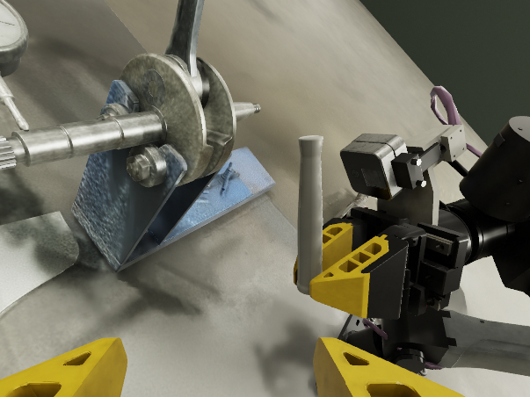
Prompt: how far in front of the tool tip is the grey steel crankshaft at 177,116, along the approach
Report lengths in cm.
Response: 16.4 cm

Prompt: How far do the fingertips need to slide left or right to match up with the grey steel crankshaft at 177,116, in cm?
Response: Left by 3.5 cm

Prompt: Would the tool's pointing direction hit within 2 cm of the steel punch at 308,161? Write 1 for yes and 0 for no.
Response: 0

